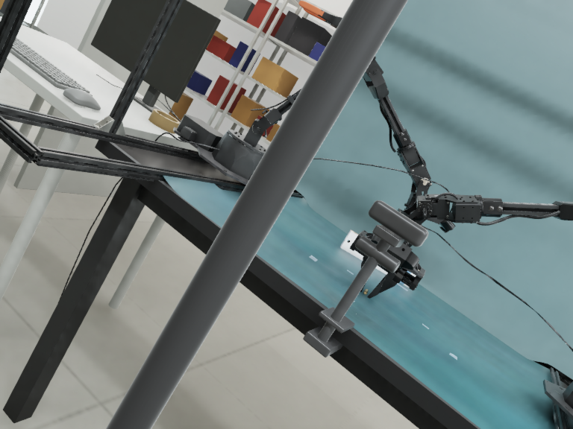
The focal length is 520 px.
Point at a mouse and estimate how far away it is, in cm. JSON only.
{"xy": [79, 98], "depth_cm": 129.1}
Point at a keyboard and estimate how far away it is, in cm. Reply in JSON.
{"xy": [26, 53], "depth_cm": 145.6}
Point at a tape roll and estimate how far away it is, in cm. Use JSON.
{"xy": [155, 118], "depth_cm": 161.5}
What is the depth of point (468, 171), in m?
1.48
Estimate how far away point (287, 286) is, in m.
0.90
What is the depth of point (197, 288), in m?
0.46
